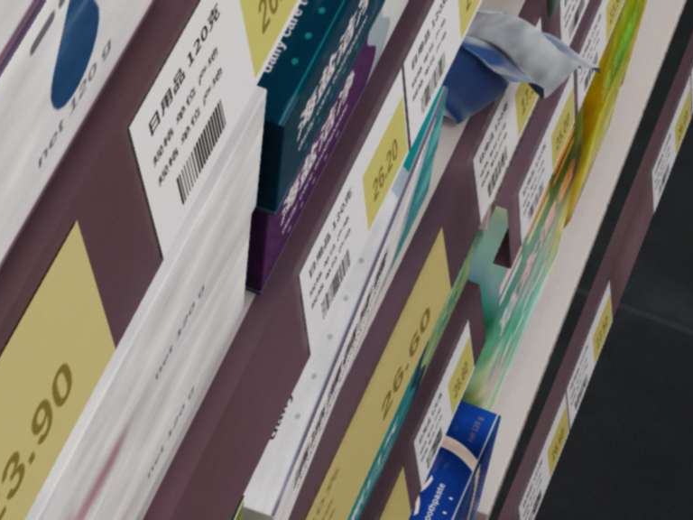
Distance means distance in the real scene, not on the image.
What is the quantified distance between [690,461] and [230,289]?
111.8 cm

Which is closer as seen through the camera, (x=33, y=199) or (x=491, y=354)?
(x=33, y=199)

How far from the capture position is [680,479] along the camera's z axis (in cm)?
183.5

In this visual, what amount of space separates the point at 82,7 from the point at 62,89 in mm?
17

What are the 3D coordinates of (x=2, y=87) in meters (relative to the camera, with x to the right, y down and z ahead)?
(-0.061, -0.031, 0.471)

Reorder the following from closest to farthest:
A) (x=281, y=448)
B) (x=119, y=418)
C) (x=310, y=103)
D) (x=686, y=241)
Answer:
(x=119, y=418) → (x=310, y=103) → (x=281, y=448) → (x=686, y=241)

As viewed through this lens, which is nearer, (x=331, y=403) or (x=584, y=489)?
(x=331, y=403)

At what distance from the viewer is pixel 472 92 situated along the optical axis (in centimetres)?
113.5

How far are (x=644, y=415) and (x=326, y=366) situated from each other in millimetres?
913

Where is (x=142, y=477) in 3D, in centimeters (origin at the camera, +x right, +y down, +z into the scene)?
(-5.7, 6.0, 74.2)

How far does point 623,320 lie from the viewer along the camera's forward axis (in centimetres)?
190.4

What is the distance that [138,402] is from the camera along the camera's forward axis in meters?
0.695

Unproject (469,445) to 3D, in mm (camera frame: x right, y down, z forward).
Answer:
(68, 103, 1478)

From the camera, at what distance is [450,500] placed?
1.457 metres

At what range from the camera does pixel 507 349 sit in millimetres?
1565

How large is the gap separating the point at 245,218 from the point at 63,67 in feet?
0.802

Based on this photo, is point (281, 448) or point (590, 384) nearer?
point (281, 448)

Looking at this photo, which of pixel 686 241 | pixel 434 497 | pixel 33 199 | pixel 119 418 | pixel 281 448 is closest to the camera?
pixel 33 199

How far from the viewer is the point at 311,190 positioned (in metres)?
0.821

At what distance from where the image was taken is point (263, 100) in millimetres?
710

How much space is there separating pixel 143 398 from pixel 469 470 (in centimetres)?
78.2

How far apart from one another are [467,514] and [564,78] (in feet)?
1.457

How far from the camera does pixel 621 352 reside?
1889 millimetres
